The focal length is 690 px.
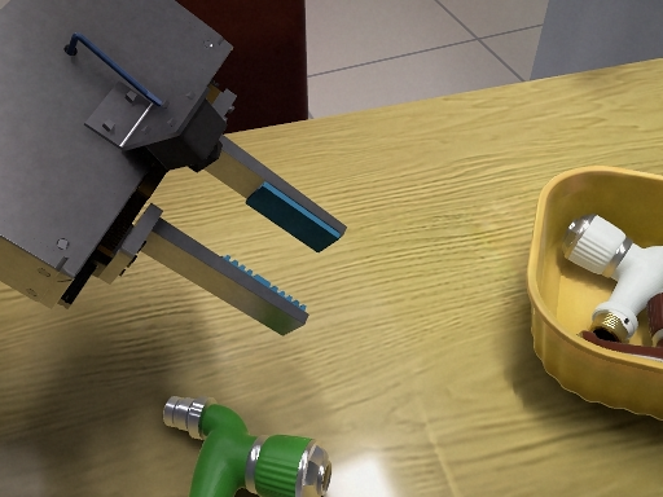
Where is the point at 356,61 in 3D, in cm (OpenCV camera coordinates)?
(7.5, -55.9, 205.3)

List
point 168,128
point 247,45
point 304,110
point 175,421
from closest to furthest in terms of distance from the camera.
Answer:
point 168,128, point 175,421, point 247,45, point 304,110

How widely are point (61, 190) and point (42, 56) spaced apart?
59 mm

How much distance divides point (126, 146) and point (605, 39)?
91.8 centimetres

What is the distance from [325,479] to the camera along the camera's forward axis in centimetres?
34.9

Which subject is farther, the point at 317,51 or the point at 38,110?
the point at 317,51

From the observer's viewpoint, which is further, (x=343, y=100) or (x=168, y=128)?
(x=343, y=100)

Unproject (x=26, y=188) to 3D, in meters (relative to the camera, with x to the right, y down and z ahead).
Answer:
(-0.114, -0.023, 0.257)

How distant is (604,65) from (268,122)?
578 mm

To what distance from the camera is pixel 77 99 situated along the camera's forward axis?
280mm

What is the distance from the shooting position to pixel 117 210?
27.3cm

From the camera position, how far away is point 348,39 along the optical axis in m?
2.143

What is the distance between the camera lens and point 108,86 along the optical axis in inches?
11.39

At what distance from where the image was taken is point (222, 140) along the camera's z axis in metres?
0.323

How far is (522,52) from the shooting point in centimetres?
208.7

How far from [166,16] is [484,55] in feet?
6.239

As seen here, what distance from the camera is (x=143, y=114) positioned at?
29.1cm
